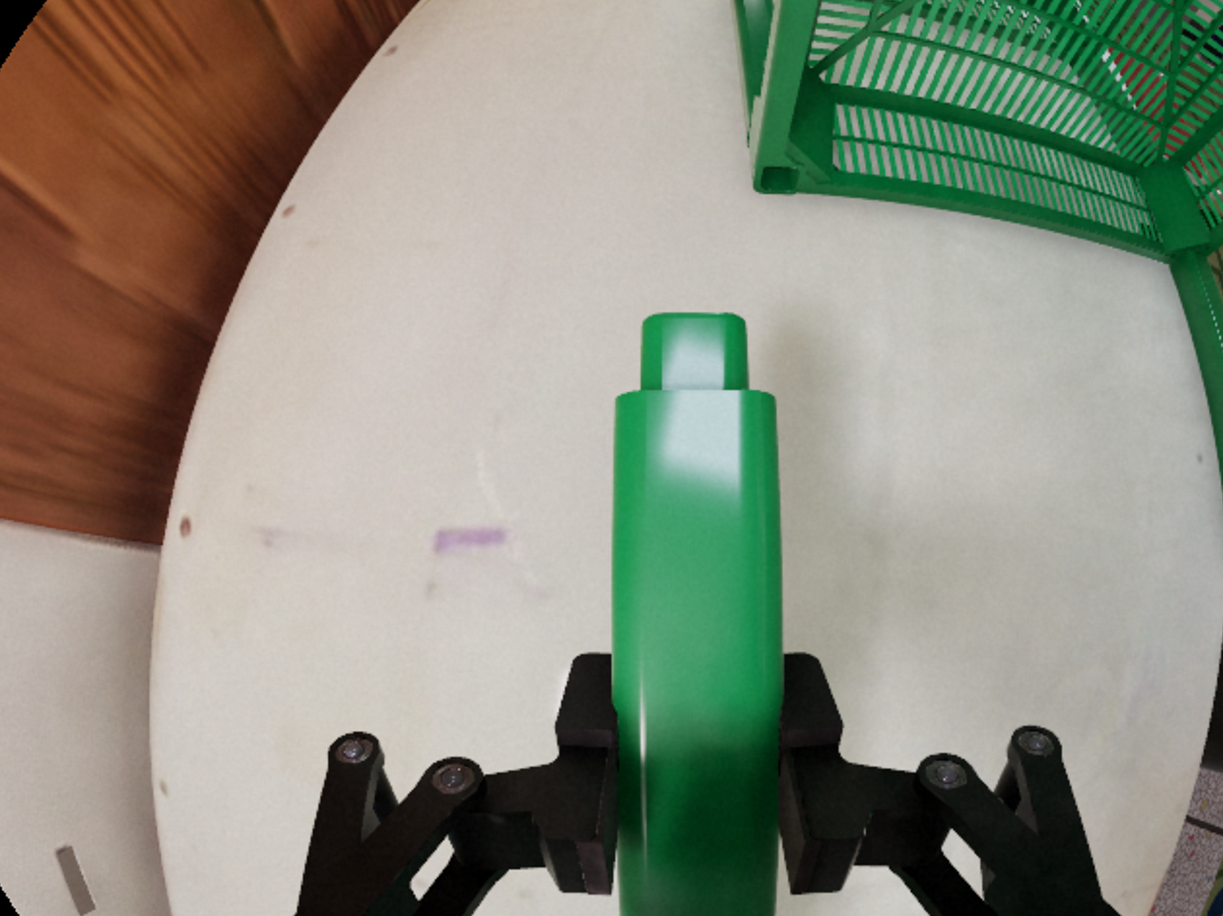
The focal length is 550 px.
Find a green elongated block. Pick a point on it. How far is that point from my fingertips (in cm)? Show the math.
Where the fingertips would meet: pixel (695, 708), depth ≈ 8.0 cm
Green elongated block: pixel (711, 544), depth ≈ 6.9 cm
Ahead = object depth − fingertip depth = 6.9 − 8.0 = -1.1 cm
Right of the fingertips ≈ 0.2 cm
Down from the fingertips ≈ -2.8 cm
Straight-line distance = √(ahead² + right² + down²) = √((-1.1)² + 0.2² + (-2.8)²) = 3.0 cm
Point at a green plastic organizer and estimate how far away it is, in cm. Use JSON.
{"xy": [800, 98], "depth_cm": 19.1}
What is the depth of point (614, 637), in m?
0.07
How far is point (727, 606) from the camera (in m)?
0.07
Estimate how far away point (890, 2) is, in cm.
24.5
